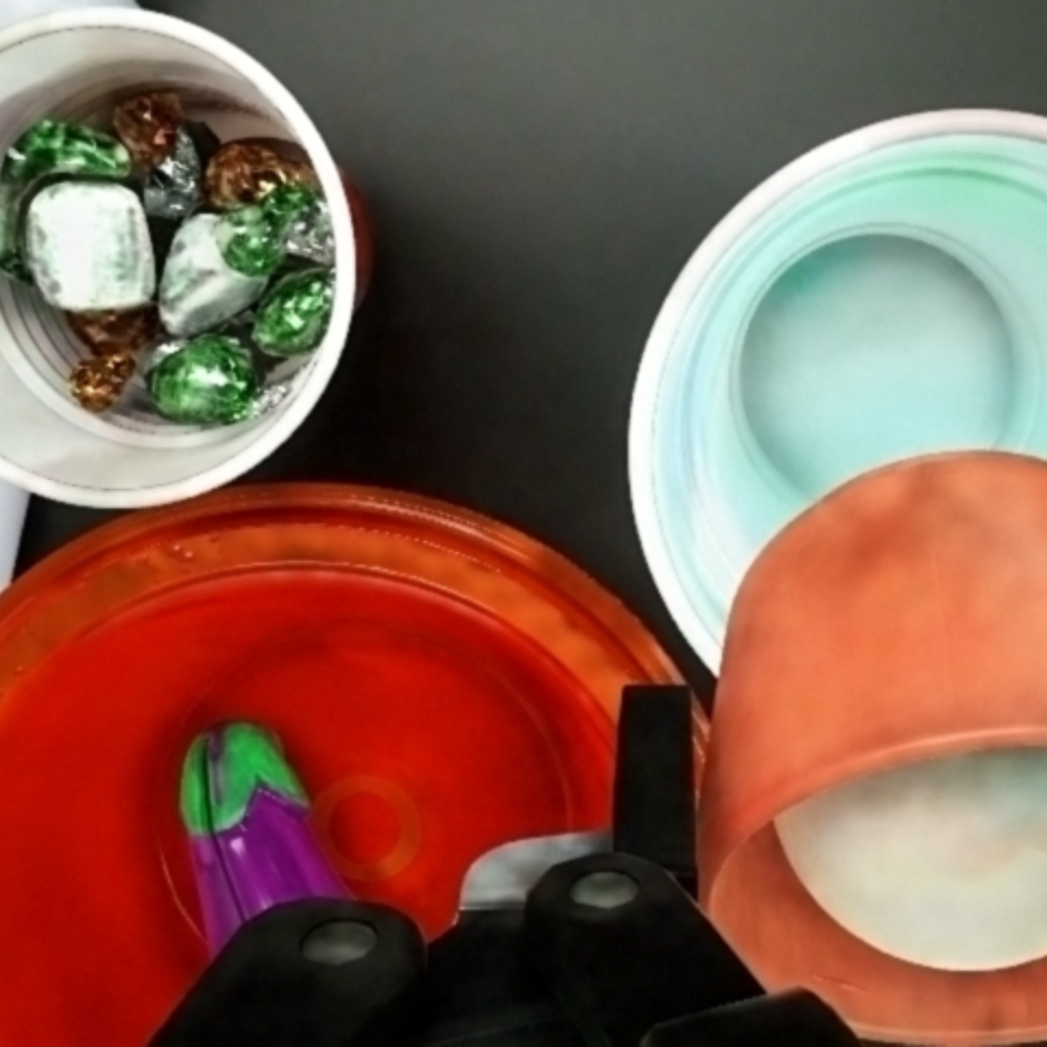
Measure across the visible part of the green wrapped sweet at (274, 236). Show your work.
True size ~ 1.2 cm
Opposite edges: (266, 193), (279, 263)
Size in pixels = sqrt((279 - 266)**2 + (263 - 193)**2) = 71 px
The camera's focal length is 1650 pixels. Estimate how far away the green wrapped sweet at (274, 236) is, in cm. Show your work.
Distance = focal length * true size / size in pixels = 1650 * 1.2 / 71 = 27.9 cm
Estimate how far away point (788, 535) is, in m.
0.162
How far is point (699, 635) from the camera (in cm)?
24.7
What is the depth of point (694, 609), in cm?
25.0
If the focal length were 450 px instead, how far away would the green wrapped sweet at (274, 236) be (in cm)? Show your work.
Distance = focal length * true size / size in pixels = 450 * 1.2 / 71 = 7.6 cm
